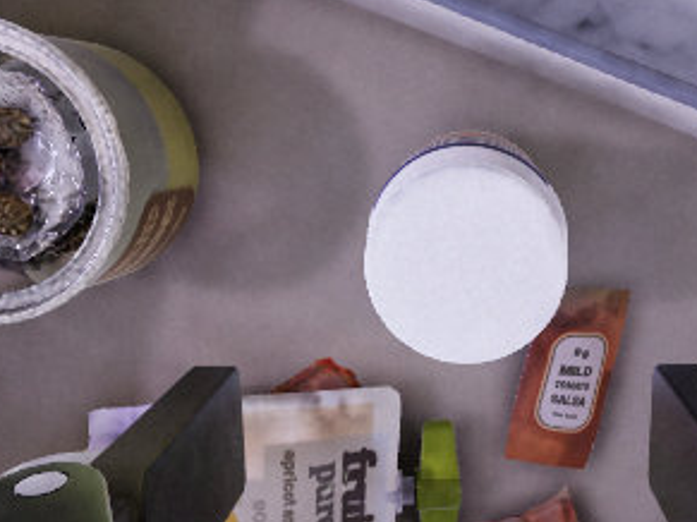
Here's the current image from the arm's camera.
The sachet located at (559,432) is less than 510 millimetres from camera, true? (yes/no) Yes.
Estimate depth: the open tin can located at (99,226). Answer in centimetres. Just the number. 22.4
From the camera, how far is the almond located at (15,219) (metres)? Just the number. 0.243
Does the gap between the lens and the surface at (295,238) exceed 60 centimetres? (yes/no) No.
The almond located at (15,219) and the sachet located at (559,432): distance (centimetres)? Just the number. 18.9
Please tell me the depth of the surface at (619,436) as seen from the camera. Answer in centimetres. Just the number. 27.0
